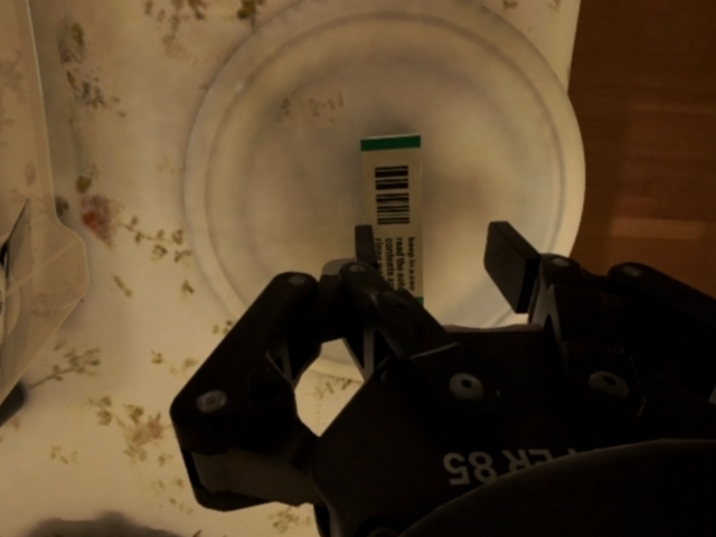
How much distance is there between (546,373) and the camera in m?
0.086

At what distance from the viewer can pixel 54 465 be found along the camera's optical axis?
34.2cm

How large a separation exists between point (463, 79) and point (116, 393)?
1.157 ft

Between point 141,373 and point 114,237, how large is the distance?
0.368 feet

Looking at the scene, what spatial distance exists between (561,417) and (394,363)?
1.31 inches

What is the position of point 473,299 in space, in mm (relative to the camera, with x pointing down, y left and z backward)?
(23, -84, -292)

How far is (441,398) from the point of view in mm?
72

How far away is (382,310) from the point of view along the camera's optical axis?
96 millimetres

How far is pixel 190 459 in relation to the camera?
83mm

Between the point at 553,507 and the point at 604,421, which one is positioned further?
the point at 604,421

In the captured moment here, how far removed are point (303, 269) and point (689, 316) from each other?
0.222 meters

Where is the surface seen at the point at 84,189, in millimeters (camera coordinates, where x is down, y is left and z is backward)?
(-55, 193, -271)

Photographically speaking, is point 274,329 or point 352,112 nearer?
point 274,329

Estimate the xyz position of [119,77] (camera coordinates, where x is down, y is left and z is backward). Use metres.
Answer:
(-0.120, 0.152, -0.243)

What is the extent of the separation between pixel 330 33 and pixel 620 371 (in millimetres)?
219

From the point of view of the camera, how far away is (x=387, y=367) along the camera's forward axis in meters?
0.090

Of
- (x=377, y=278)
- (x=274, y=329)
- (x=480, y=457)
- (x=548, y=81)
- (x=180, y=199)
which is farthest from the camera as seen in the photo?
(x=180, y=199)

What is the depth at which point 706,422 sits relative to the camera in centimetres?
7.5

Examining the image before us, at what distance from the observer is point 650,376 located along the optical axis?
0.085 m

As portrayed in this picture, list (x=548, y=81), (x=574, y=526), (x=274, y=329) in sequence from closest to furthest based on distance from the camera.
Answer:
1. (x=574, y=526)
2. (x=274, y=329)
3. (x=548, y=81)

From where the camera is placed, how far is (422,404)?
0.078m

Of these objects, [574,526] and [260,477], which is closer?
[574,526]

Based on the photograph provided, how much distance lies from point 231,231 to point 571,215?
0.221m
